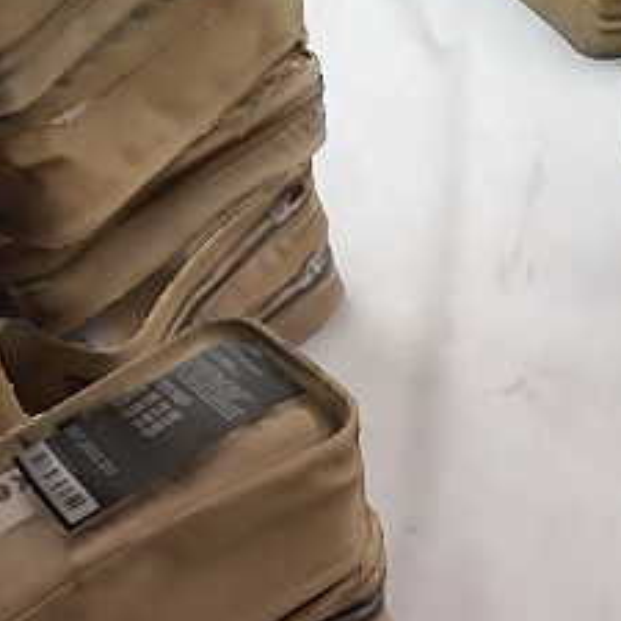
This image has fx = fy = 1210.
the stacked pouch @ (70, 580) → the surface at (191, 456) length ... 5.3cm
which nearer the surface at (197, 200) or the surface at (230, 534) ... the surface at (230, 534)
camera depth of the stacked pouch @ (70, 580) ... 32.7cm
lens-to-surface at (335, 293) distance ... 63.6cm
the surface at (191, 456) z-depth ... 35.8cm
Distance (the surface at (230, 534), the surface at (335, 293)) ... 30.0cm
